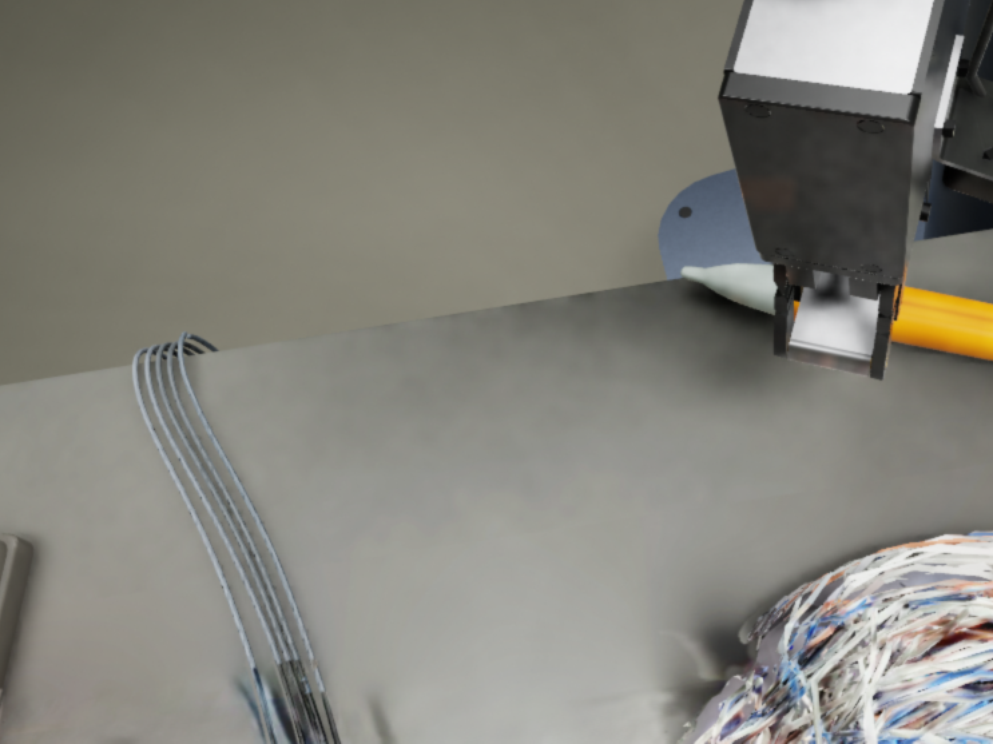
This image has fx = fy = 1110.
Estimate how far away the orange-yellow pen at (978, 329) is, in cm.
44.4
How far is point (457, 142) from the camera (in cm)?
151.1
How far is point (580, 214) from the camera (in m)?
1.41
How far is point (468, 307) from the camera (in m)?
1.39
